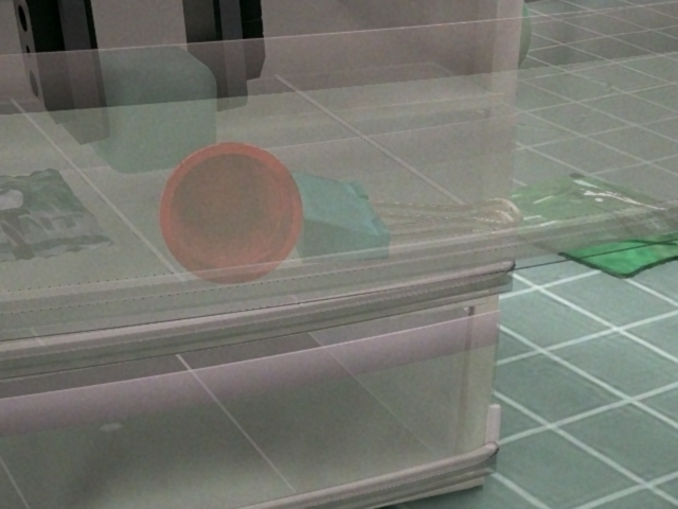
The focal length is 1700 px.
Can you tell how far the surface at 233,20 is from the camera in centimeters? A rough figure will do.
40cm.
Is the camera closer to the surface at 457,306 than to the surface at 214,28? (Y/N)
N.
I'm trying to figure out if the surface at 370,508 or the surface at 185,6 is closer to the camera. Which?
The surface at 185,6.
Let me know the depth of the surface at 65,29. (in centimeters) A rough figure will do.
39cm.
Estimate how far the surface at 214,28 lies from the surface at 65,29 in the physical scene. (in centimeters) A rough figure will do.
4cm.
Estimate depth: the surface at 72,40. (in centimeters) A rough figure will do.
39cm.
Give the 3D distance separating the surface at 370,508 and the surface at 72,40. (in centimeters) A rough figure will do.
21cm.
